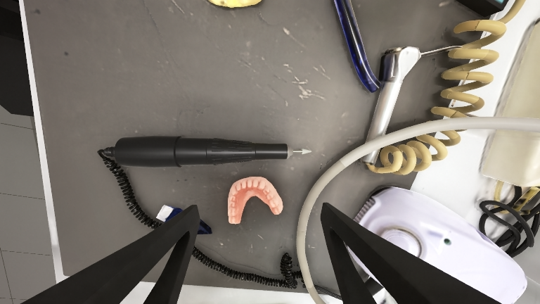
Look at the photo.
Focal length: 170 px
1. Give me the direct distance from the blue toothbrush at [358, 58] to the black coiled cord at [286, 274]. Tell me briefly.
Around 24.8 centimeters, point to point.
2. Give me the direct distance from the light grey hose at [422, 128] to the black rotary handpiece at [163, 153]. Tell me briefly.
Around 22.9 centimeters, point to point.
3. Give me the direct distance from the tan coiled hose at [486, 24] to the pink dental cast at [238, 187]. Tell me briefly.
Around 24.8 centimeters, point to point.
